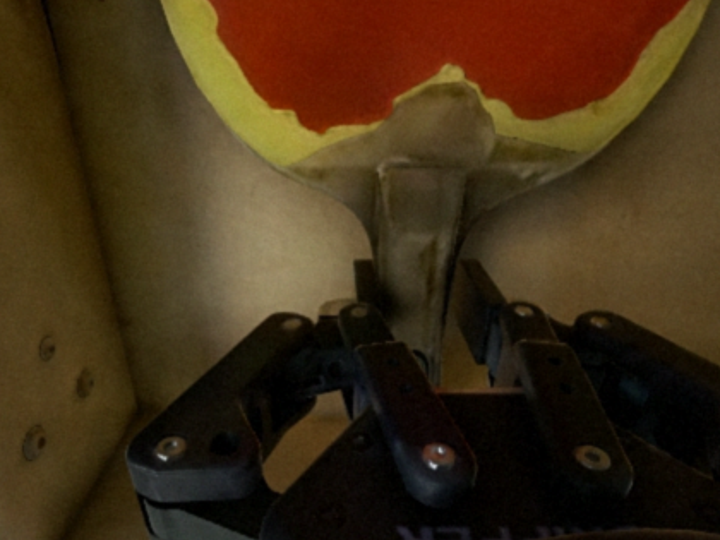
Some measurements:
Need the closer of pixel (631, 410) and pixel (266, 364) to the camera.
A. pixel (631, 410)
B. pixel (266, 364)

B

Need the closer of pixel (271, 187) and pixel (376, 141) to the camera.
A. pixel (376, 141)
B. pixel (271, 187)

A

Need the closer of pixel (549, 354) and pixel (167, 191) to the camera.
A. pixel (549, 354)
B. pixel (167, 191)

A

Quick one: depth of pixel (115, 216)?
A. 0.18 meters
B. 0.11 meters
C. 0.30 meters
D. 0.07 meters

A

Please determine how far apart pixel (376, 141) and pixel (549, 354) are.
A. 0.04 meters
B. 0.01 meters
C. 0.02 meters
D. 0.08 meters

D

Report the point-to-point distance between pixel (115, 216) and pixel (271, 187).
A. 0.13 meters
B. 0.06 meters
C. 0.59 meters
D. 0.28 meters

B

